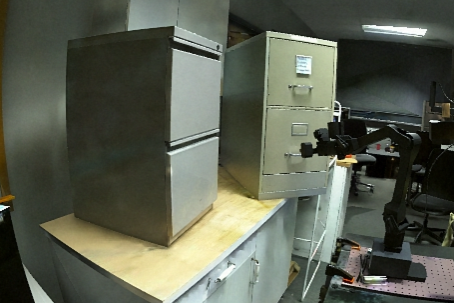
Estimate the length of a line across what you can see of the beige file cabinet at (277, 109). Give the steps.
Real size ≈ 76.8 cm
Opposite edges: (274, 198), (281, 33)
Size in the image = √((281 - 274)² + (198 - 33)²) = 165 px
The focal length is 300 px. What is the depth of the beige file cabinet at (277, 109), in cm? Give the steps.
Depth = focal length · real size / size in the image = 300 · 76.8 / 165 = 139.6 cm
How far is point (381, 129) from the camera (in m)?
0.938
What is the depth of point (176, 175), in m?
0.887
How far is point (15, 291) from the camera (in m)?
0.567
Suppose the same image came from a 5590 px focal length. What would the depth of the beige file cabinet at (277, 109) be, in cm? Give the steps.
Depth = focal length · real size / size in the image = 5590 · 76.8 / 165 = 2601.9 cm
